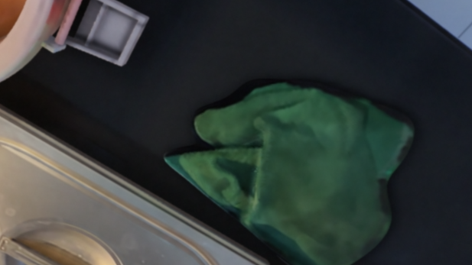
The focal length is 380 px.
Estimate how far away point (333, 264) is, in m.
0.339
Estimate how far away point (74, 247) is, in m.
0.365
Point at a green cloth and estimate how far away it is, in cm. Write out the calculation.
Position in the image: (272, 145)
Opposite edges: (245, 226), (356, 95)
Size in the image = sqrt((356 - 245)**2 + (226 - 95)**2) = 172 px
Actual size ~ 14.1 cm
Depth = focal length * actual size / size in the image = 380 * 14.1 / 172 = 31.2 cm
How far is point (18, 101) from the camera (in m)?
0.306
